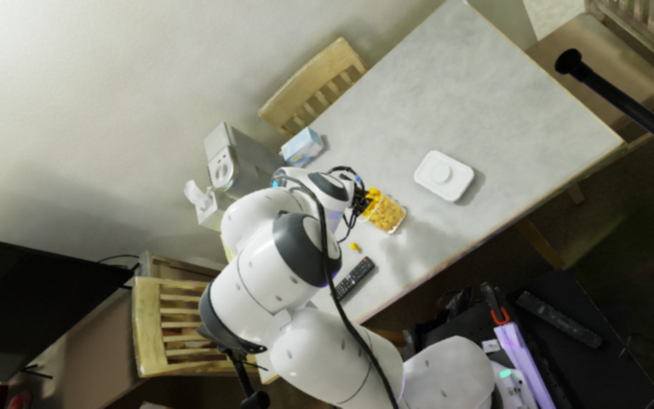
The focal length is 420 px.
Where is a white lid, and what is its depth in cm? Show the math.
Location: (448, 176)
Edges: (434, 192), (453, 159)
Apparent size = √((453 − 434)² + (192 − 159)²) = 38 px
Real size ≈ 10.5 cm
Distance = focal length × real size ÷ apparent size = 420 × 10.5 ÷ 38 = 116.1 cm
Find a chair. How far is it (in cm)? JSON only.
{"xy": [152, 323], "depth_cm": 169.2}
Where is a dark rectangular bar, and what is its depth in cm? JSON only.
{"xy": [553, 317], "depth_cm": 94.9}
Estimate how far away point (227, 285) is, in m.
0.549
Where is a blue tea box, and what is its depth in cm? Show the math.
Location: (297, 145)
Edges: (286, 161), (319, 135)
Apparent size = √((319 − 286)² + (161 − 135)²) = 42 px
Real size ≈ 15.1 cm
Distance = focal length × real size ÷ apparent size = 420 × 15.1 ÷ 42 = 151.0 cm
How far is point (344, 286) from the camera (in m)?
1.261
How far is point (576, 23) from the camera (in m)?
1.432
